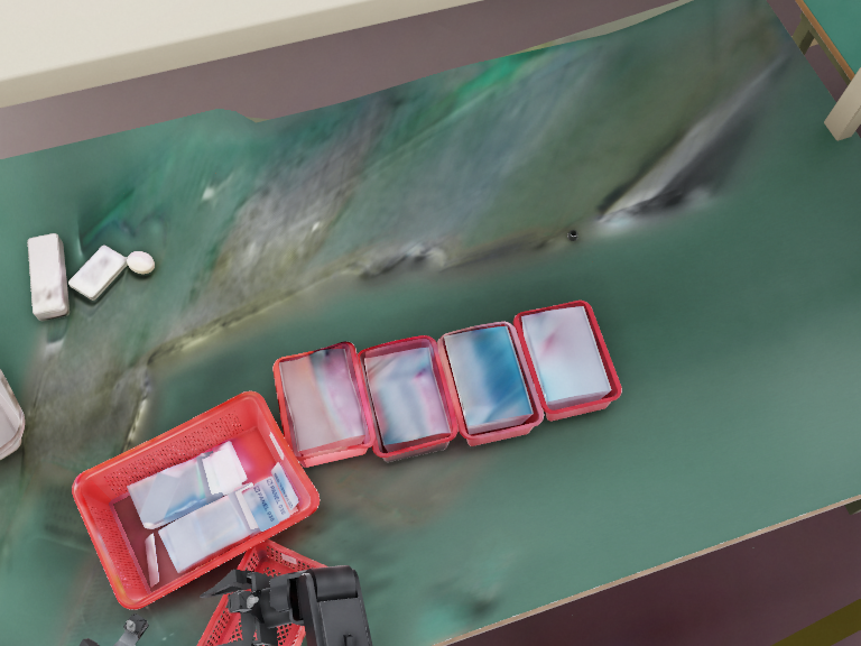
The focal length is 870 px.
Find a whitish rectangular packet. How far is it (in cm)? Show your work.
Location: (194, 536)
Endpoints: (168, 553), (249, 509)
Apparent size = sqrt((249 - 168)^2 + (553 - 509)^2) = 92 px
Actual size ≈ 15.2 cm
Depth = focal length * actual size / apparent size = 870 * 15.2 / 92 = 143.7 cm
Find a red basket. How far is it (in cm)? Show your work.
Location: (524, 367)
Endpoints: (476, 325), (505, 438)
Apparent size = sqrt((505 - 476)^2 + (438 - 325)^2) = 117 px
Actual size ≈ 22.1 cm
Depth = focal length * actual size / apparent size = 870 * 22.1 / 117 = 164.3 cm
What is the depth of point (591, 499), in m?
1.570
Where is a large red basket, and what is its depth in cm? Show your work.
Location: (104, 508)
Endpoints: (95, 548), (291, 450)
Apparent size = sqrt((291 - 95)^2 + (548 - 450)^2) = 219 px
Actual size ≈ 35.1 cm
Depth = focal length * actual size / apparent size = 870 * 35.1 / 219 = 139.4 cm
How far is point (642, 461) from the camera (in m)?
1.605
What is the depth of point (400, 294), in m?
1.747
